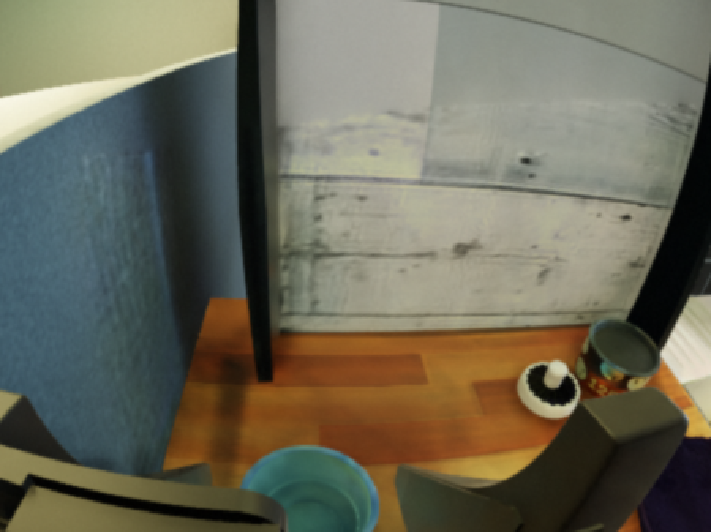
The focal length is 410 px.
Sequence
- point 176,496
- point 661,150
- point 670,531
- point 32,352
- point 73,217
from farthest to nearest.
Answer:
point 661,150 > point 670,531 > point 73,217 > point 32,352 > point 176,496

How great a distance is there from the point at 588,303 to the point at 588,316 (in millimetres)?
16

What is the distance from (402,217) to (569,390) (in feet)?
0.539

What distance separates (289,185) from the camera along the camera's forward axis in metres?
0.232

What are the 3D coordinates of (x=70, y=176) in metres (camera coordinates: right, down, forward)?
(-0.096, -0.030, 0.110)

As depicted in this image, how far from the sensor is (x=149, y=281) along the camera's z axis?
0.190 m

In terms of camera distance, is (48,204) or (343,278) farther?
(343,278)

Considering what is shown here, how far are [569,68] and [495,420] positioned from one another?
0.738 ft

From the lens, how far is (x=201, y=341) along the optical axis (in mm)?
276

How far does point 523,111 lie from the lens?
0.220 metres

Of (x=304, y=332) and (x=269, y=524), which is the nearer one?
(x=269, y=524)

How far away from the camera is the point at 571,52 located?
0.200 meters

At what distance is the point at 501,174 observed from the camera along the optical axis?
24.2cm

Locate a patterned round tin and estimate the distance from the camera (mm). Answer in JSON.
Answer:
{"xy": [621, 352], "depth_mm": 254}

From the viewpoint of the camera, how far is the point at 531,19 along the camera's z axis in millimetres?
189

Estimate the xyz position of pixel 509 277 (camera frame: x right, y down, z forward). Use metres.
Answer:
(0.115, 0.009, 0.288)

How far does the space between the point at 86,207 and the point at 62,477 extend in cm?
12.1

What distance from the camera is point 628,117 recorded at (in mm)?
224

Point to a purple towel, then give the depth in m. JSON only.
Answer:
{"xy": [684, 505], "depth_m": 0.161}
